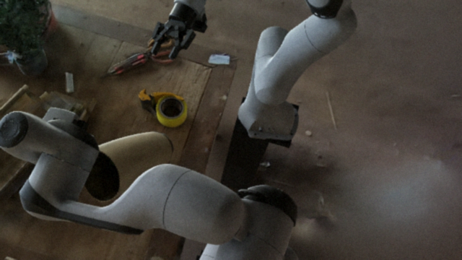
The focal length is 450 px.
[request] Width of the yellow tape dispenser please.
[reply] approximately 0.11 metres
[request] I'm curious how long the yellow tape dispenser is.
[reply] approximately 0.17 metres
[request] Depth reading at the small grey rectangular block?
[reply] approximately 1.64 metres
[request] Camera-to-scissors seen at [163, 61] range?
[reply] approximately 1.71 metres
